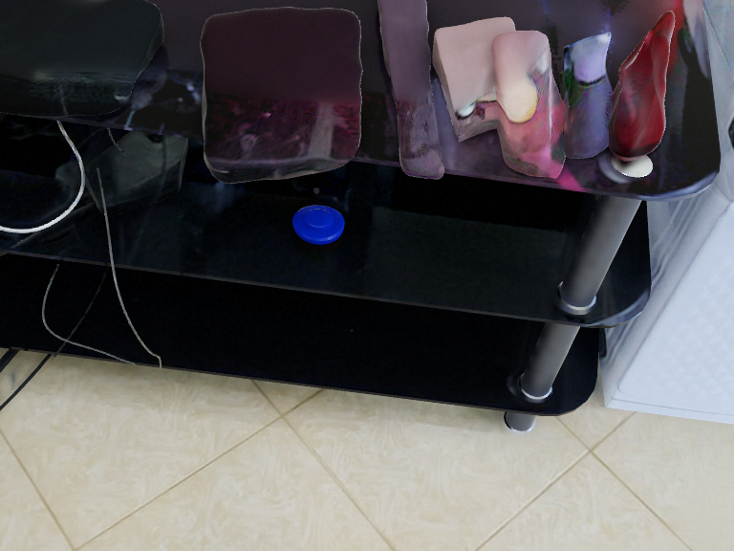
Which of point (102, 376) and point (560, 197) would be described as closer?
point (560, 197)

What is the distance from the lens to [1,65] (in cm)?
69.6

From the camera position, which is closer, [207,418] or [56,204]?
[56,204]

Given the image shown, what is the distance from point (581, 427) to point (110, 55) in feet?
2.44

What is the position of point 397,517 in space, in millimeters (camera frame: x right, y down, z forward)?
(37, 295, 988)

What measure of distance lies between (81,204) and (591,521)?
71.2 cm

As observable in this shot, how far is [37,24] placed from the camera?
717 millimetres

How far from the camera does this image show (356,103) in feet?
2.34

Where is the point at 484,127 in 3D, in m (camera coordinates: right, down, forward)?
(0.105, -0.132, 0.721)

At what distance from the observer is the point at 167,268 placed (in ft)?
2.78

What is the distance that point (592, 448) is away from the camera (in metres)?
1.06

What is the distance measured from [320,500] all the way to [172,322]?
289 mm

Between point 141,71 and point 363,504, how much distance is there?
0.57 meters

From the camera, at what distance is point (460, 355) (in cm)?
103.0

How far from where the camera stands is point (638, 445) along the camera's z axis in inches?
42.18

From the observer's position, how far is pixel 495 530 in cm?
98.5

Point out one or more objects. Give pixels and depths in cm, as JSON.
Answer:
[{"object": "dark narrow slab", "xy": [407, 50], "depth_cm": 77.2}, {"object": "dark rounded slab", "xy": [291, 116], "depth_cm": 69.0}, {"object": "pink rounded block", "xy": [513, 58], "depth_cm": 73.7}, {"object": "blue bottle cap", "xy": [329, 222], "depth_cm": 87.6}]

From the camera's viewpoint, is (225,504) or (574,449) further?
(574,449)
